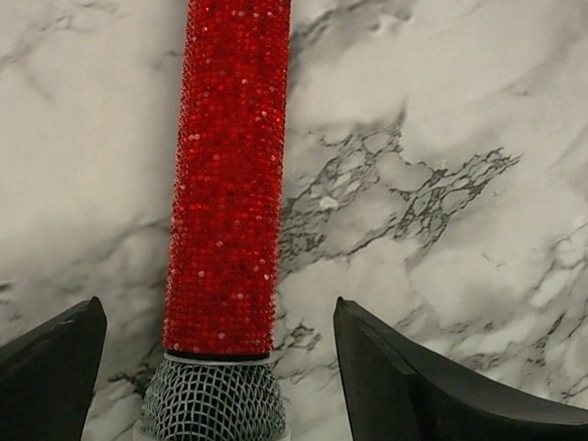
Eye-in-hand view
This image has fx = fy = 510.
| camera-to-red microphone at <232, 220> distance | 16.9 centimeters |
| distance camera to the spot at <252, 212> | 17.2 centimeters |
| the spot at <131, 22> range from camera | 21.4 centimeters |
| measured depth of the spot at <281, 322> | 21.3 centimeters |
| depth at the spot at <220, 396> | 15.9 centimeters |
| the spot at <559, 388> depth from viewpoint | 23.3 centimeters |
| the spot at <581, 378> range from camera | 23.5 centimeters |
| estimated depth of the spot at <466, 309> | 22.8 centimeters |
